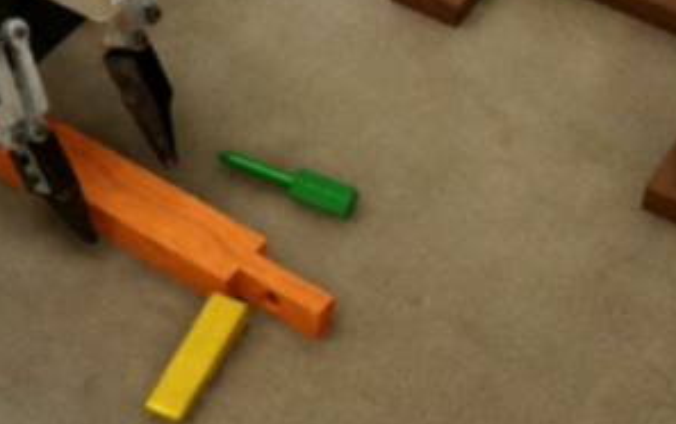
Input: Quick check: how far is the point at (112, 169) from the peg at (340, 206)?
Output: Approximately 0.3 feet
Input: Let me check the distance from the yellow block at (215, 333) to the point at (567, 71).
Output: Approximately 0.8 feet
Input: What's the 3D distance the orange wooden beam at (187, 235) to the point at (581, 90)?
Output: Approximately 0.7 feet
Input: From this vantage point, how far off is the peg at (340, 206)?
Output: Approximately 4.5 feet
